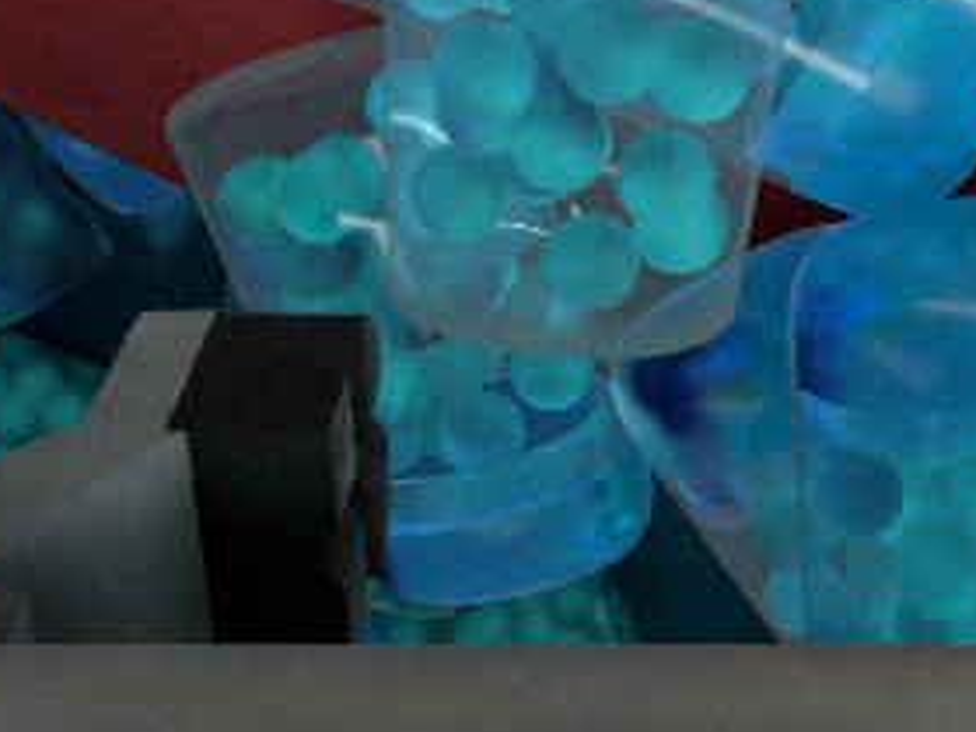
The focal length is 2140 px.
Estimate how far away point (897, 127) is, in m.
0.211
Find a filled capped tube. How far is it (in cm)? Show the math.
Position in the image: (603, 92)
Opposite edges: (385, 87), (769, 124)
Size in pixels = sqrt((769 - 385)^2 + (124 - 87)^2) = 386 px
True size: about 3.5 cm
Depth = focal length * true size / size in pixels = 2140 * 3.5 / 386 = 19.4 cm
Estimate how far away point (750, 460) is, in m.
0.235
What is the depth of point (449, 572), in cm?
24.6
